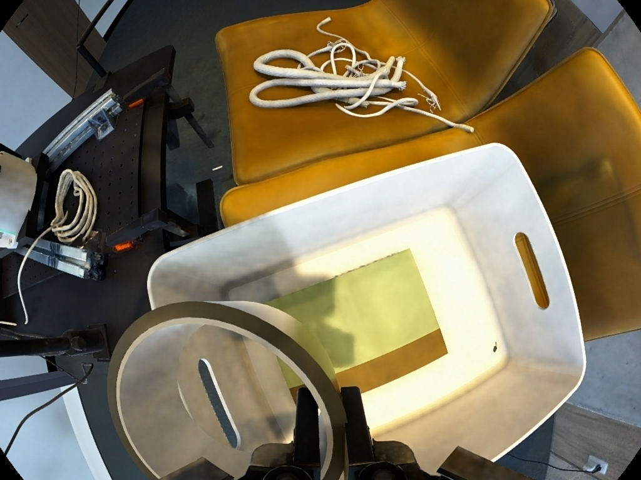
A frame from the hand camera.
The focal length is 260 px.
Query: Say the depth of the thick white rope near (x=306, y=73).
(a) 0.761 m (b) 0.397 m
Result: b
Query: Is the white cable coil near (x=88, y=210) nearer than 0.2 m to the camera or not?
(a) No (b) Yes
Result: a
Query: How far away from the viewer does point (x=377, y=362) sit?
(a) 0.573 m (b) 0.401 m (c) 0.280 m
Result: c
